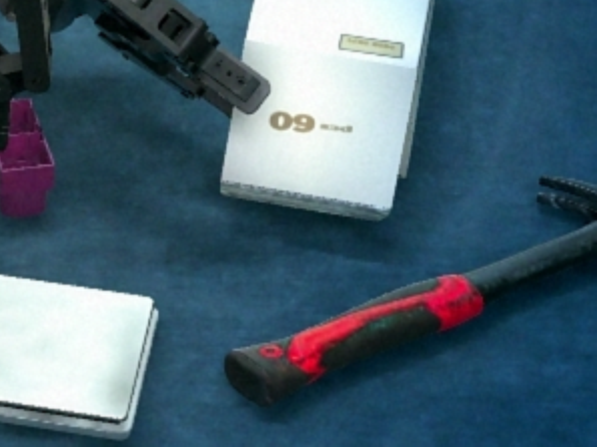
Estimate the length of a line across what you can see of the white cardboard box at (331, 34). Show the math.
True span ≈ 10.3 cm
Endpoints: (248, 20), (426, 50)
Span in pixels = sqrt((426 - 248)^2 + (50 - 20)^2) = 181 px
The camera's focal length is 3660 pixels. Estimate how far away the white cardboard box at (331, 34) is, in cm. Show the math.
Distance = focal length * true span / span in pixels = 3660 * 10.3 / 181 = 208.3 cm
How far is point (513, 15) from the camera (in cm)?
225.7
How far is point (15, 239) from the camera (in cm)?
208.2
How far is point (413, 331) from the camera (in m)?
2.007
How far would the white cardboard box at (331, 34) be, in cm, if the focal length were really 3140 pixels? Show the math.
Distance = focal length * true span / span in pixels = 3140 * 10.3 / 181 = 178.7 cm
